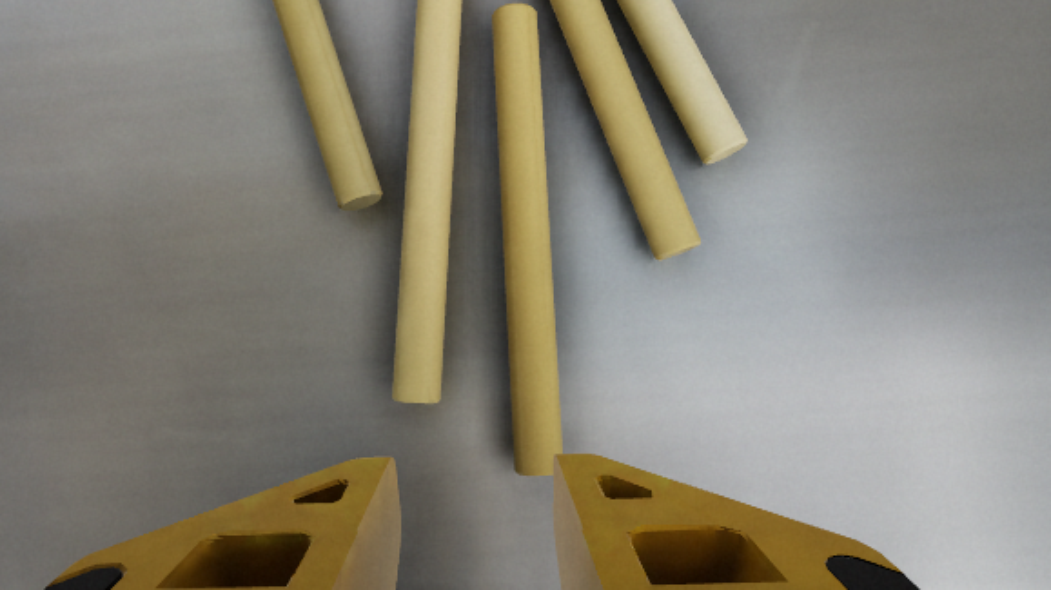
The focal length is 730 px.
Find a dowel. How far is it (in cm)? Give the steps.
Pixel: (532, 258)
Edge pixels: (514, 4), (539, 475)
Size in the image = sqrt((539 - 514)**2 + (475 - 4)**2) = 472 px
Physical size ~ 9.0 cm
Depth = focal length * physical size / size in the image = 730 * 9.0 / 472 = 13.9 cm
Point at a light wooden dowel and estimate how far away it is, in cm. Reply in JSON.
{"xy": [431, 245], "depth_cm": 13.9}
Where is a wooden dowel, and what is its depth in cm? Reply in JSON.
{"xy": [318, 95], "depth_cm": 14.5}
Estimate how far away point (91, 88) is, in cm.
16.0
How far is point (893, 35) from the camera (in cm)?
14.7
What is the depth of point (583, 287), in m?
0.14
